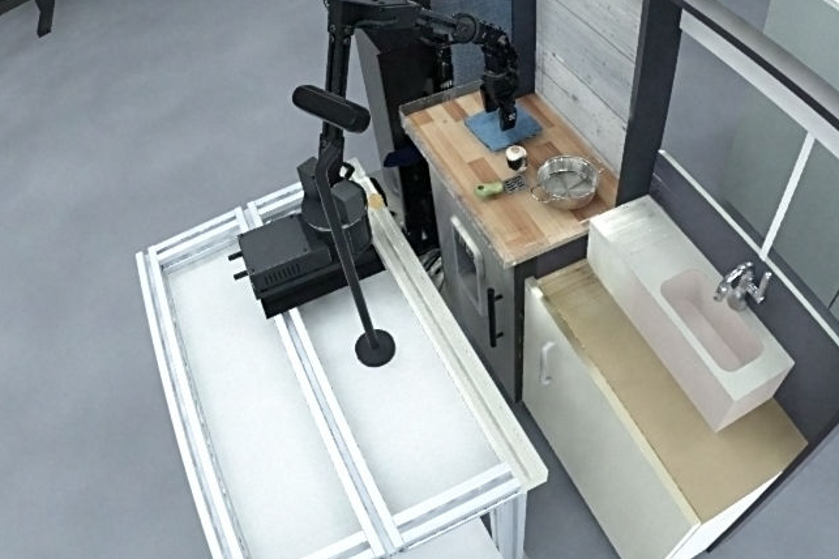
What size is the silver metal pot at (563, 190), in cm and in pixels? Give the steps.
Actual size: about 9.5 cm
Edge pixels: (539, 170), (595, 189)
Size in the image = sqrt((595 - 539)^2 + (189 - 170)^2) = 59 px
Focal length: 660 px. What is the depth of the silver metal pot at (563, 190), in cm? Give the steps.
Depth = focal length * actual size / size in the image = 660 * 9.5 / 59 = 106.3 cm
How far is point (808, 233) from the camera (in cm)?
139.2
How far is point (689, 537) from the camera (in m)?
0.850
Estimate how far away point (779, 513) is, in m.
1.200
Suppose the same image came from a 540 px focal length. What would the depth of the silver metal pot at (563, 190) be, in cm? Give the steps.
Depth = focal length * actual size / size in the image = 540 * 9.5 / 59 = 86.9 cm
